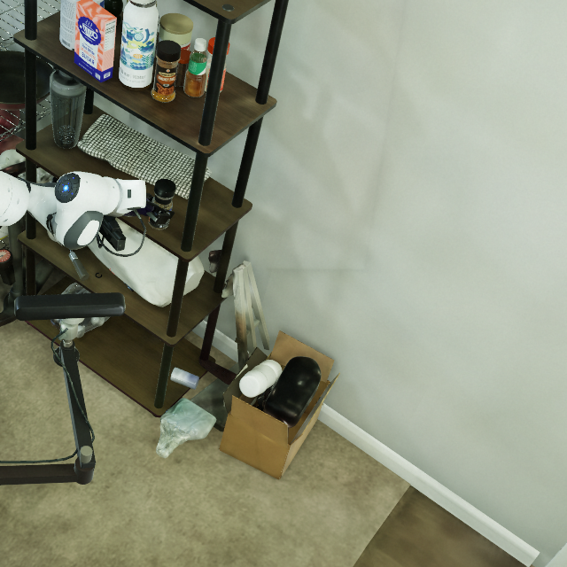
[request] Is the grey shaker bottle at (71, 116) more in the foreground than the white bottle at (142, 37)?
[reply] nope
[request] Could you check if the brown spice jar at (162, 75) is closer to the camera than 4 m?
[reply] yep
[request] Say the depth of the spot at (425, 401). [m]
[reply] ~2.71 m
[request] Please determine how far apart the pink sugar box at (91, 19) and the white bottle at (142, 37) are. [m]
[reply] ~0.12 m
